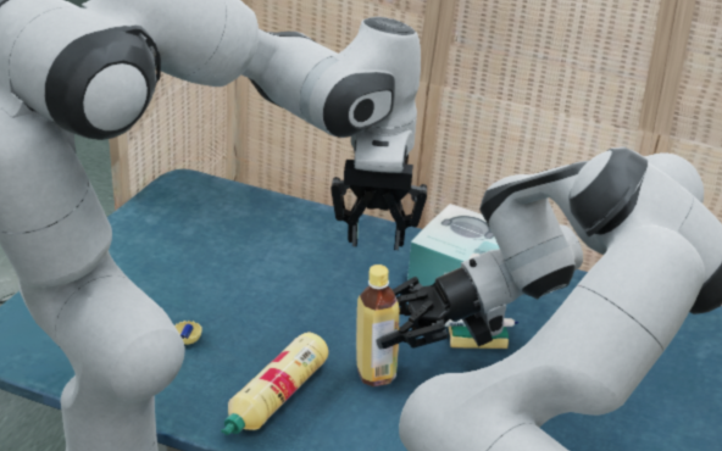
If I'm looking through this camera, how far away is the corn tea bottle located at (370, 313)? Answer in m. Just the number.
=> 1.58
I want the depth gap: how far behind the yellow bottle located at (251, 401) is the spot at (423, 154)? Answer in m. Just the number.
=> 0.72
Given 5 m, is the spot at (167, 224) nearer the camera than that?
=> Yes.
Which sits closer to the camera, the spot at (422, 438) or the spot at (322, 35), in this frame?
=> spot at (422, 438)
Give me the depth of the spot at (675, 345). Answer in m. Just the number.
=> 1.78
